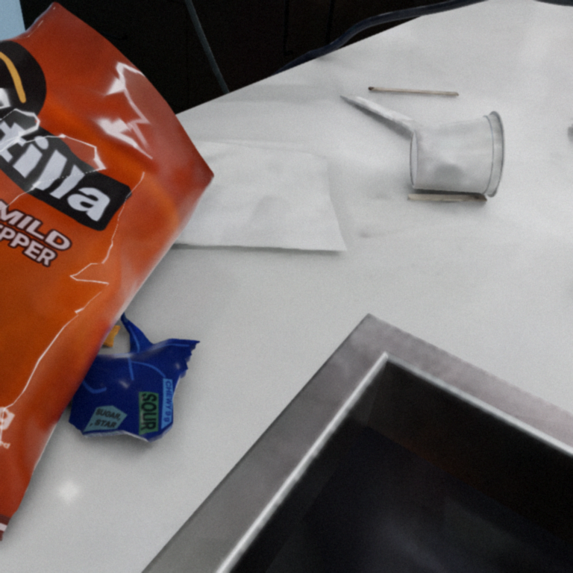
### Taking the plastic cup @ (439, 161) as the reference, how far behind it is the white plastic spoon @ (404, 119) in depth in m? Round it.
0.09

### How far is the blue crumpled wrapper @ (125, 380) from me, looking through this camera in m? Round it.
0.18

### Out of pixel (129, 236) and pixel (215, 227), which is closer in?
pixel (129, 236)

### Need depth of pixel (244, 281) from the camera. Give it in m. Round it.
0.25

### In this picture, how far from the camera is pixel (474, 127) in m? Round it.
0.31

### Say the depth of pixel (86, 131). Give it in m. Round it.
0.19

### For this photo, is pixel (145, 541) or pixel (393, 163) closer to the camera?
pixel (145, 541)

